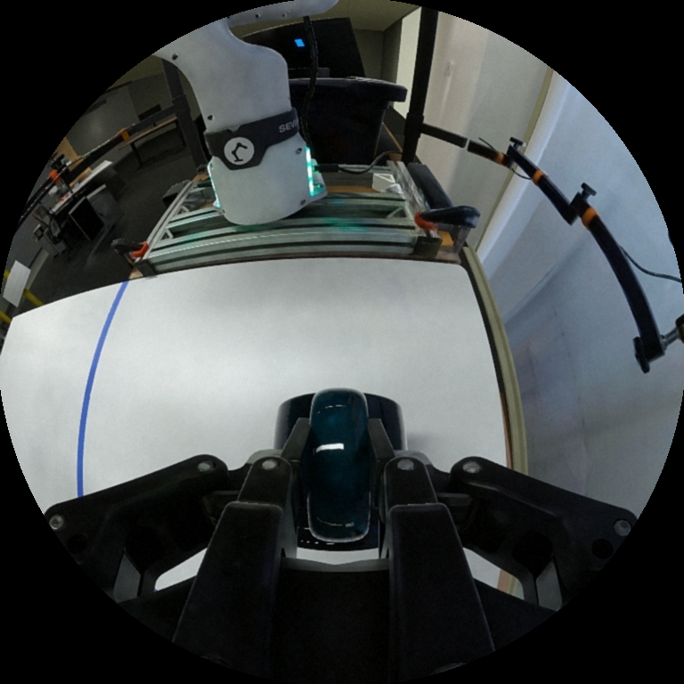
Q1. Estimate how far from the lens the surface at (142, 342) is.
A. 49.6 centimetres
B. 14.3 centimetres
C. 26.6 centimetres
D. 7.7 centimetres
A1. C.

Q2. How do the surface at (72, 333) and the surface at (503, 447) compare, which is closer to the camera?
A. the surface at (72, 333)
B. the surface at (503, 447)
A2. B.

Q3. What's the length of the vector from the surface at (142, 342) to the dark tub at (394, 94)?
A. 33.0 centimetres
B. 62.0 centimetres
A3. B.

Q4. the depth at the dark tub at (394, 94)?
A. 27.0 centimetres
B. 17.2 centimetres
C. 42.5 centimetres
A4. A.

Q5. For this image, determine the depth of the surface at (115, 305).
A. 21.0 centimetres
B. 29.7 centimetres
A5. B.

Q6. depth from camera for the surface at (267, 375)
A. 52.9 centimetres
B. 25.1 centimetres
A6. B.

